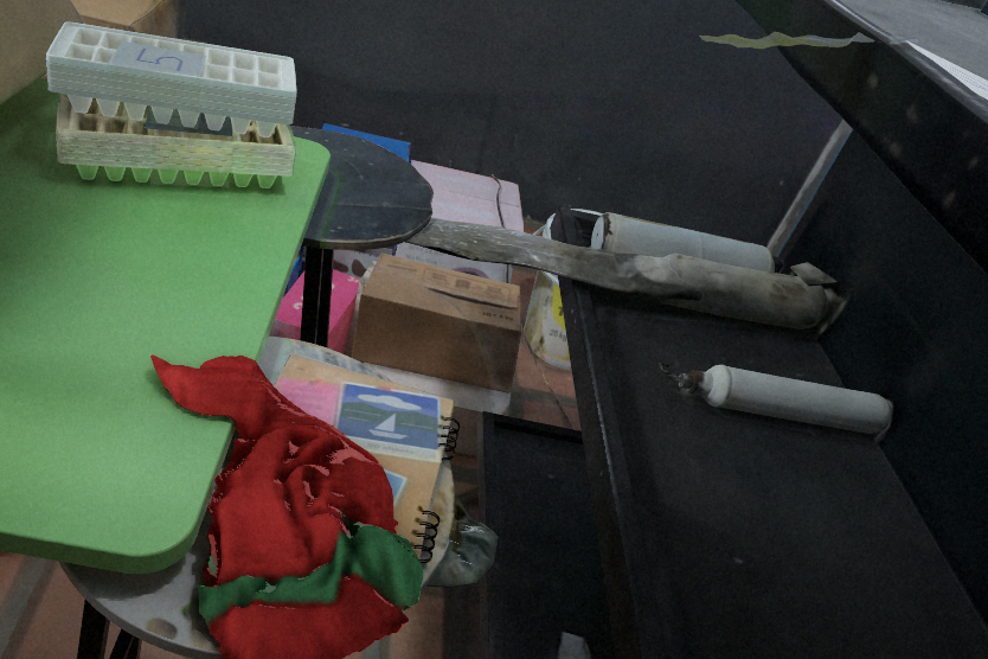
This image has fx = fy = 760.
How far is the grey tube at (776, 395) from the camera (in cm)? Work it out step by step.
Actual size ≈ 26.0 cm
Endpoints: (665, 377), (891, 415)
Size in pixels = √((891 - 665)² + (415 - 377)²) = 229 px
Distance from the camera = focal length × actual size / size in pixels = 760 × 26.0 / 229 = 86.3 cm
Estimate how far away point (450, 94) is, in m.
2.241
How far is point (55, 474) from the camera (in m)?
0.518
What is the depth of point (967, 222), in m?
0.344
